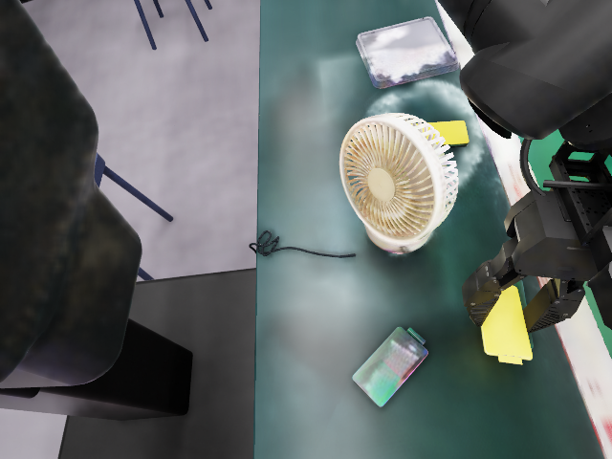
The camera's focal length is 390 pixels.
Q1. i need the depth for the stool at (142,198)
(A) 139.6 cm (B) 73.8 cm
A1. A

Q2. the depth at the cream desk fan at (402,205)?
(A) 26.5 cm (B) 42.2 cm
A2. B

Q3. What distance is the spot at (20,198) from the camera at?
(A) 11.8 cm (B) 24.1 cm
A3. B

Q4. the camera and the spot at (12,85) more than 57 cm apart?
(A) Yes (B) No
A4. B

Q5. For this image, is the camera closer to the spot at (2,360) or not, when compared with the spot at (521,267)?
(A) Yes (B) No
A5. A

Q6. How much distance separates the camera from the spot at (133,430)?
(A) 43.1 cm (B) 9.6 cm (C) 91.4 cm (D) 20.3 cm
A6. C

Q7. Is the spot at (202,352) nearer to the point the photo was taken from than the spot at (602,225)?
(A) Yes (B) No
A7. B

